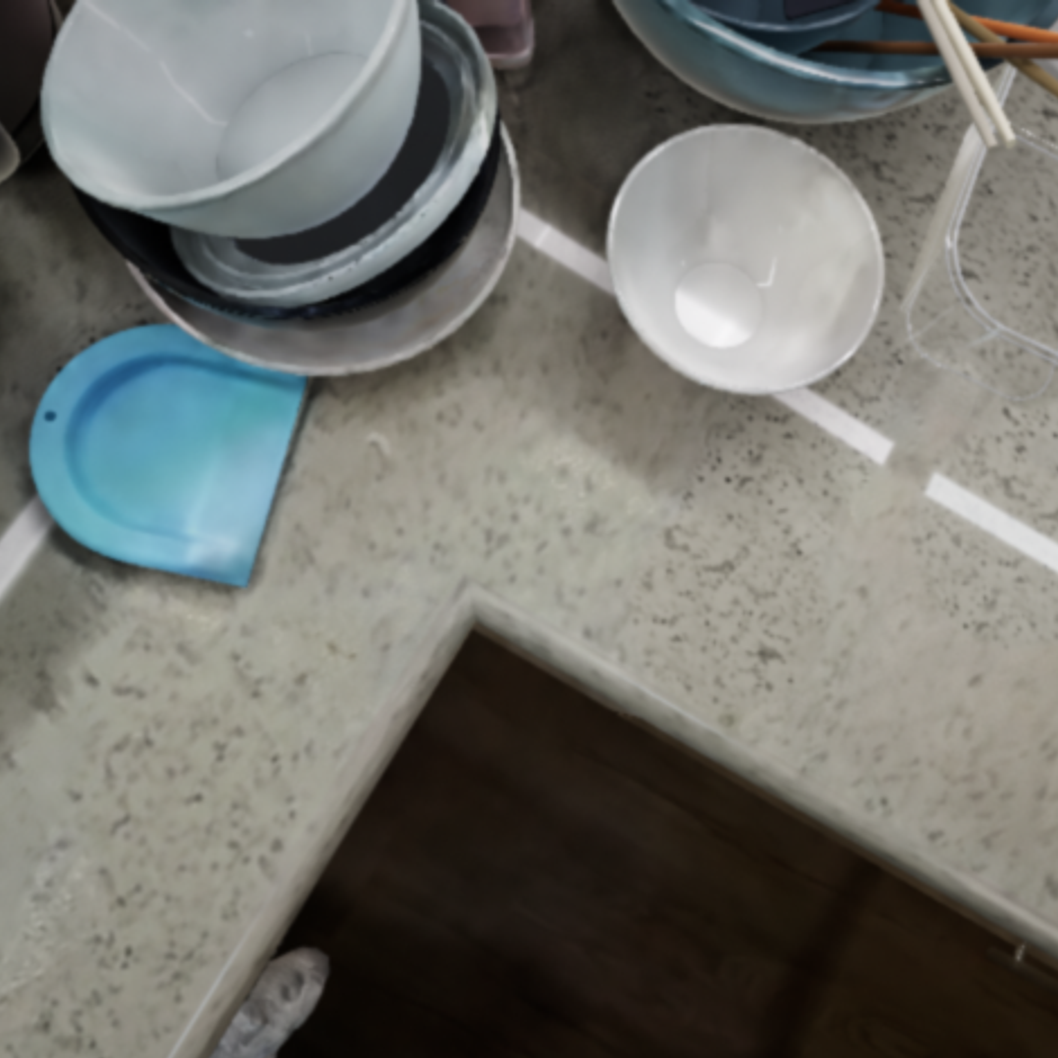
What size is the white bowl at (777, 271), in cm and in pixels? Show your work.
Real size: about 13.0 cm
Opposite edges: (644, 157), (846, 360)
Size in pixels = sqrt((846 - 644)^2 + (360 - 157)^2) = 286 px
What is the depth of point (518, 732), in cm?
122.7
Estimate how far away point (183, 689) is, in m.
0.39
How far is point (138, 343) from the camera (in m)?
0.39
